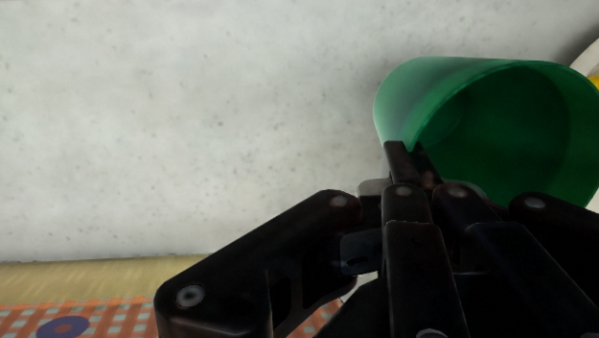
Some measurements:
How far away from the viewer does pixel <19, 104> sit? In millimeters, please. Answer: roughly 232 mm
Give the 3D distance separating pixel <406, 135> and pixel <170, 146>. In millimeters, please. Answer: roughly 145 mm
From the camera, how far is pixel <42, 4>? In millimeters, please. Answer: roughly 213 mm
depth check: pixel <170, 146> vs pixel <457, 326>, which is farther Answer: pixel <170, 146>
